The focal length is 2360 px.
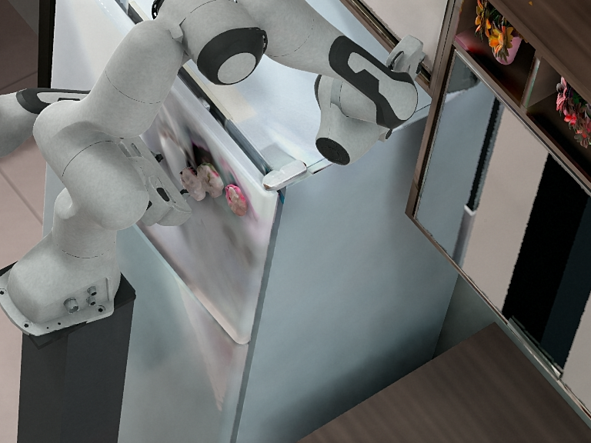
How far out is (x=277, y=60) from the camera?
3875mm

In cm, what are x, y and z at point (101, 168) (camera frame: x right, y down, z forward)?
(-31.5, -8.7, 384.2)

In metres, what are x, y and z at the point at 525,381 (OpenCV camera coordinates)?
(0.502, 0.350, 5.141)

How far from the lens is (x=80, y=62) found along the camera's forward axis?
4.761 metres

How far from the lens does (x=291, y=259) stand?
4593 mm

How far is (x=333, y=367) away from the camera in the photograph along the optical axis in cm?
513.0

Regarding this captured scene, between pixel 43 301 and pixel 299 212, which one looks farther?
pixel 299 212

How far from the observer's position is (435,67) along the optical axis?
13.900 ft

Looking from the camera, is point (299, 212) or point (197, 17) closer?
point (197, 17)

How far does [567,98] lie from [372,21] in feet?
1.822

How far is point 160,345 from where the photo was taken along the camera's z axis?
5066mm

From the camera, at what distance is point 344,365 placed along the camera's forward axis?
516.1 centimetres

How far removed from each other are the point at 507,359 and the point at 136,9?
3.984 ft

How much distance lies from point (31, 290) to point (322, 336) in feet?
3.421

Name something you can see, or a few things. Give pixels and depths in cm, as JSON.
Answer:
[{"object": "white hinge cover", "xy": [273, 182], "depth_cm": 433.8}, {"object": "cupboard door", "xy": [498, 176], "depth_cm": 422.7}]

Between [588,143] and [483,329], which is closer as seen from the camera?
[588,143]

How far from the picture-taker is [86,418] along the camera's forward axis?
4.446 meters

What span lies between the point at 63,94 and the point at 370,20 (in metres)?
0.593
